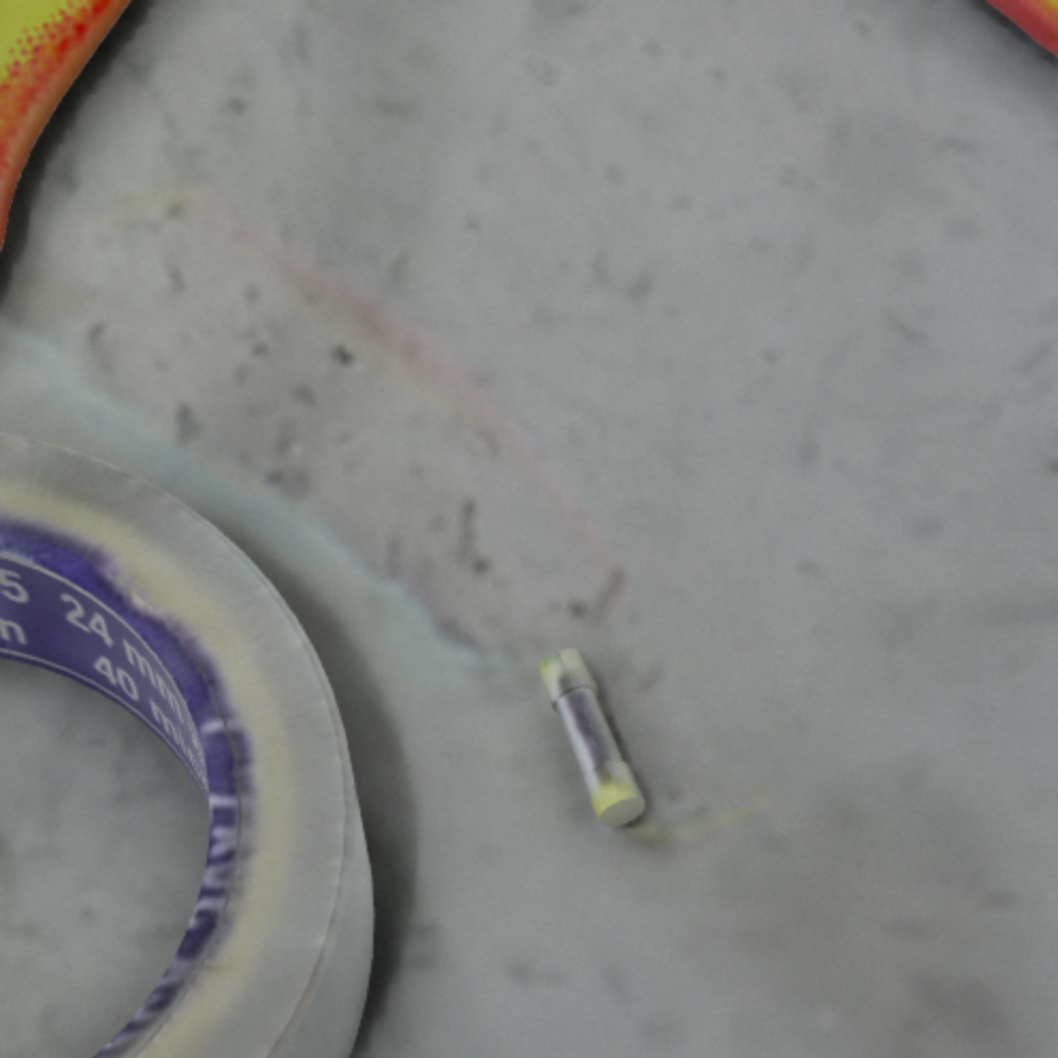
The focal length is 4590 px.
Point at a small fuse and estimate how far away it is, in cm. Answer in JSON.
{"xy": [608, 792], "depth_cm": 49.7}
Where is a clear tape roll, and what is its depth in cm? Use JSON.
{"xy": [62, 534], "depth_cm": 49.7}
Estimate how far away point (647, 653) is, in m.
0.514
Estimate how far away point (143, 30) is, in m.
0.562
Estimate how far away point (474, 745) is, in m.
0.510
